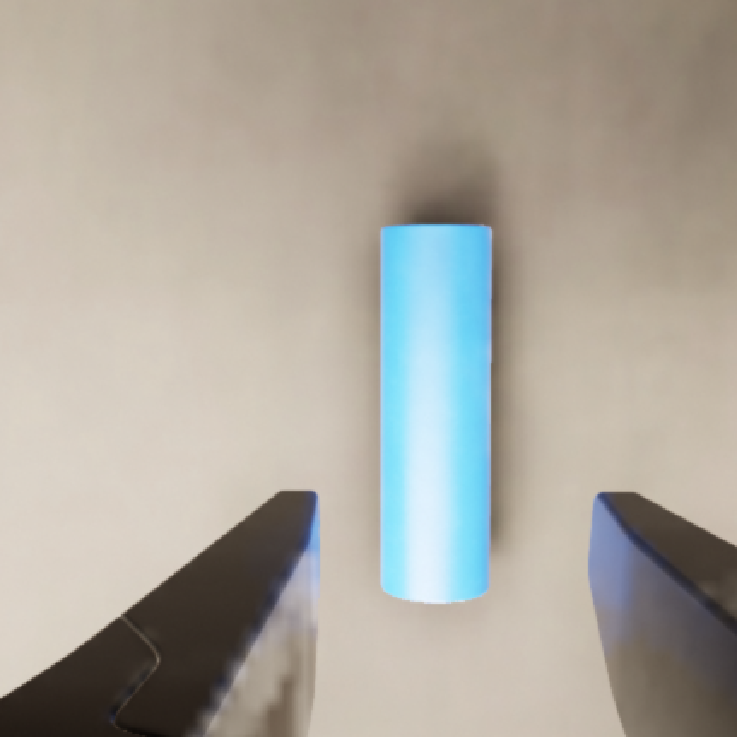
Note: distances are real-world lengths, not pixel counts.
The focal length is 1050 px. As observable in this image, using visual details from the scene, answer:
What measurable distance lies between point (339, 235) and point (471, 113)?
2.5cm

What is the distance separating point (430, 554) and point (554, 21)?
7.6 centimetres

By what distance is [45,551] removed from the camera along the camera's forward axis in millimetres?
152

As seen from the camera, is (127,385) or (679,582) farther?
(127,385)

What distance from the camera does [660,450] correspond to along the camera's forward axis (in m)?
0.151

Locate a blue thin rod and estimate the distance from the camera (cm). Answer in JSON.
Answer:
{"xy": [436, 276], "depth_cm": 13.4}

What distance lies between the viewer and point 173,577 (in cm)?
8.4

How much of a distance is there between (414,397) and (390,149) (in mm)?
37

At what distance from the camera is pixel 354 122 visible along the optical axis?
0.147m

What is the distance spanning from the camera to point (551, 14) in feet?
0.480

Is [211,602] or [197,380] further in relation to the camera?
[197,380]

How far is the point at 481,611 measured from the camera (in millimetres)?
153

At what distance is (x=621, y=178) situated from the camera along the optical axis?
148 mm

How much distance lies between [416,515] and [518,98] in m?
0.060

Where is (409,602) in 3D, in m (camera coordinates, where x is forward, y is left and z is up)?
(0.153, -0.006, -0.034)

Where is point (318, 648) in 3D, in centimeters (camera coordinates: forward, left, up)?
(15.3, 0.7, -4.1)

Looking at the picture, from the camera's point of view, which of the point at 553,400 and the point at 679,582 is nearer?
the point at 679,582

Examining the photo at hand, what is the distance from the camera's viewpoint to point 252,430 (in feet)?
0.495
